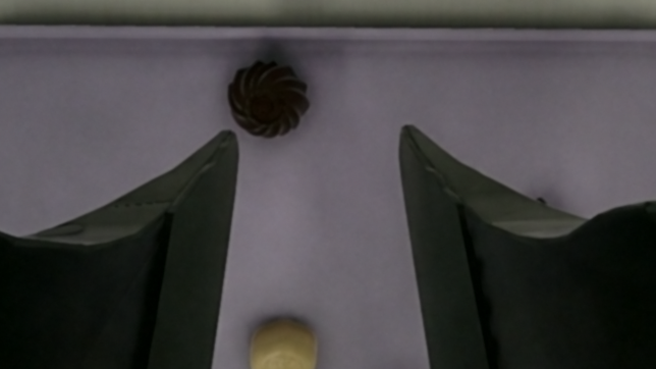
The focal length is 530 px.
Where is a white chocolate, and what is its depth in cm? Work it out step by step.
Pixel: (274, 363)
Edge pixels: (250, 363), (315, 363)
Apparent span = 315 - 250 = 65 px
Real span: about 2.5 cm
Depth = focal length * real span / apparent span = 530 * 2.5 / 65 = 20.4 cm
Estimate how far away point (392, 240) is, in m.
0.217
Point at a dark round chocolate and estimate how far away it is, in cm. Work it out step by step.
Pixel: (264, 99)
Edge pixels: (228, 99), (308, 99)
Apparent span = 308 - 228 = 80 px
Real span: about 2.9 cm
Depth = focal length * real span / apparent span = 530 * 2.9 / 80 = 19.2 cm
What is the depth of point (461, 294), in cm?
8.6
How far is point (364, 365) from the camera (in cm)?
22.7
